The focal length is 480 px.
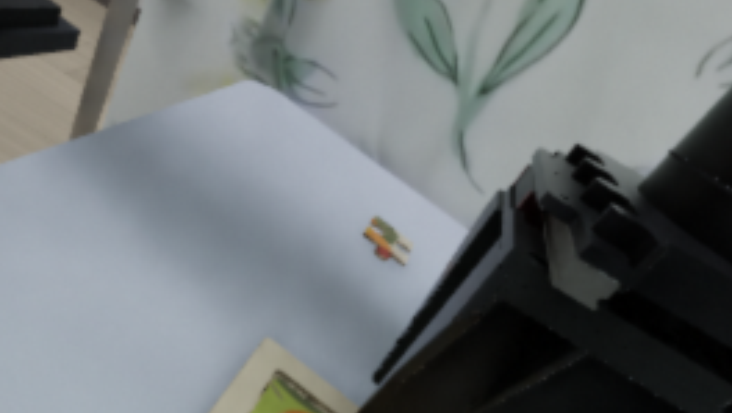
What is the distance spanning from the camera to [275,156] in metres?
0.292

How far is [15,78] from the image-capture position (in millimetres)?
1367

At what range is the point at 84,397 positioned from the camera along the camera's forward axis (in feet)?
0.381

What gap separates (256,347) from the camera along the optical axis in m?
0.167

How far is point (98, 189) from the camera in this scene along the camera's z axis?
0.588 ft

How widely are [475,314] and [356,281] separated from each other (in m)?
0.134

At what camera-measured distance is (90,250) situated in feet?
0.506

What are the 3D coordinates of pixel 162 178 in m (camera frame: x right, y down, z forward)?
(-0.094, -0.011, 0.209)

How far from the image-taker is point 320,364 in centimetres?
18.1

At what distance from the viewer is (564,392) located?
129 mm

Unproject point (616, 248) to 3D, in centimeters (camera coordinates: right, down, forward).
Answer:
(4.4, 0.9, 9.6)

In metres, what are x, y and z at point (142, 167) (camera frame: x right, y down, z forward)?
(-0.102, -0.016, 0.207)

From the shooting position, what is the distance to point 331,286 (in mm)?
224
